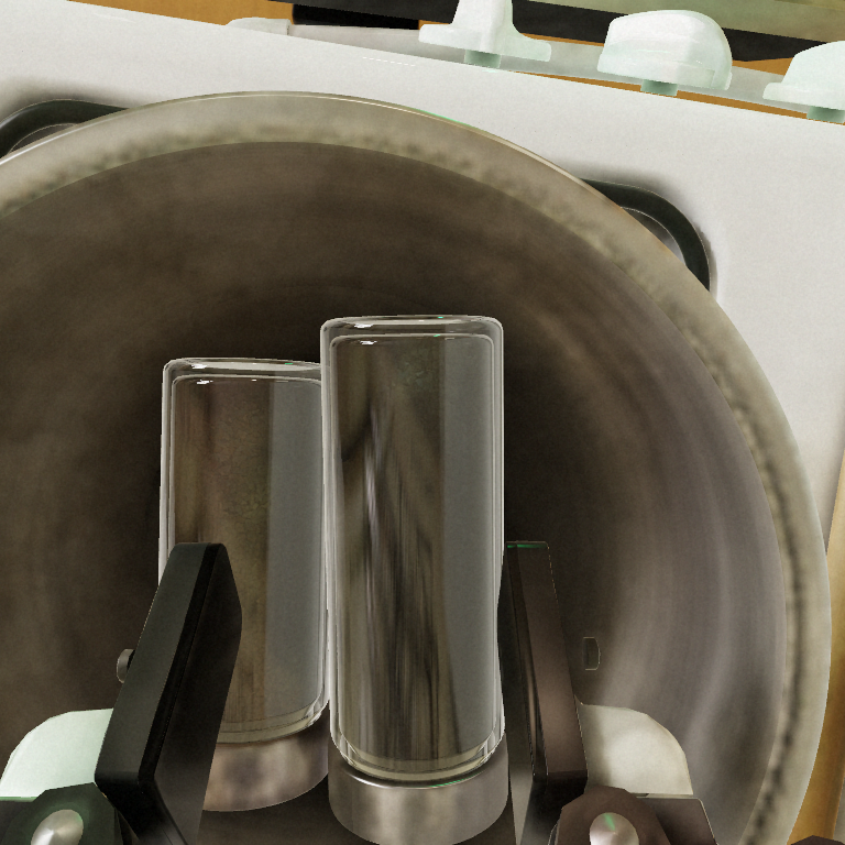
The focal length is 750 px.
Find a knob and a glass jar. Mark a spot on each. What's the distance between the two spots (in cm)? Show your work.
Knob: at (843, 88), depth ≈ 27.9 cm
Glass jar: at (409, 720), depth ≈ 15.6 cm
Difference across the image ≈ 24.4 cm
Depth difference = 27.9 - 15.6 = 12.3 cm
Straight-line distance = √(difference across the image² + depth difference²) = √(24.4² + 12.3²) = 27.3 cm
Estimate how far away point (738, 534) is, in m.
0.137
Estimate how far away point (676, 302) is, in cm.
11.9
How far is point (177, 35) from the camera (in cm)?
22.7
